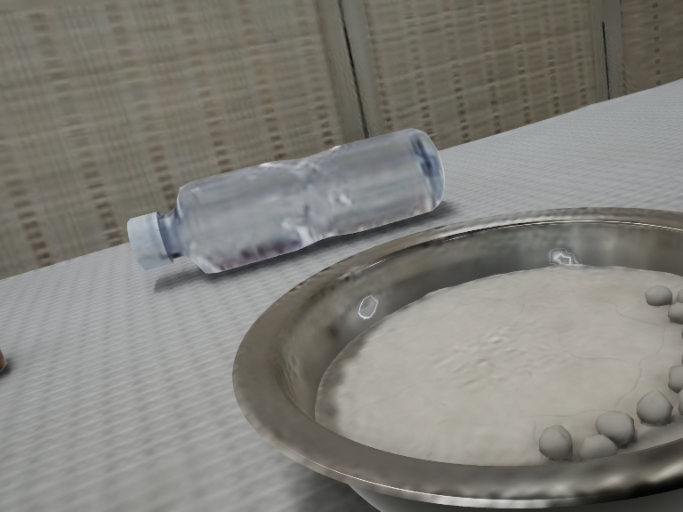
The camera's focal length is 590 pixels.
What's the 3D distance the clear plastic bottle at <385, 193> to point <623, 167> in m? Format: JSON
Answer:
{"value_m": 0.160}
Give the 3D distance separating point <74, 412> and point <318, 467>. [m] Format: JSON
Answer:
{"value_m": 0.160}
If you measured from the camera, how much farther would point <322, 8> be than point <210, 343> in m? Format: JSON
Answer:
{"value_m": 0.400}
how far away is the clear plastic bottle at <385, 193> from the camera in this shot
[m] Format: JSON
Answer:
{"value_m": 0.337}
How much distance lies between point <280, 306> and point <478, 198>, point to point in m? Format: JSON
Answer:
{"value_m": 0.237}
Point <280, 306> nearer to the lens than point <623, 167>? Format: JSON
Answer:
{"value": true}
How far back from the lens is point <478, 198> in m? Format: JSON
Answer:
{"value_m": 0.374}
